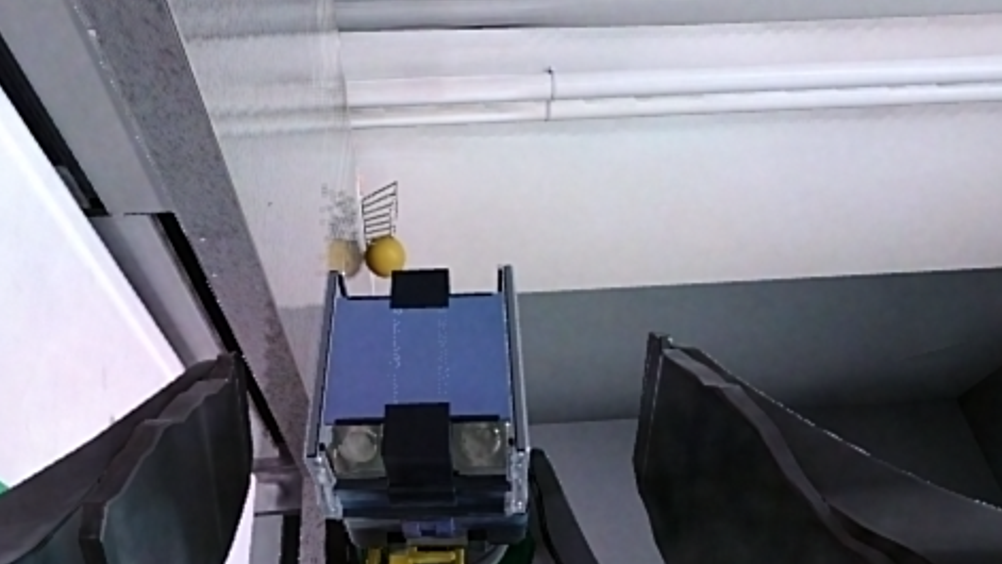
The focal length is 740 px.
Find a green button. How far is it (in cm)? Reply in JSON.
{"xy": [443, 526], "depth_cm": 11.0}
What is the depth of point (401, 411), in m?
0.10
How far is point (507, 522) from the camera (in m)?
0.11
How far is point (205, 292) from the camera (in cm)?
90.4
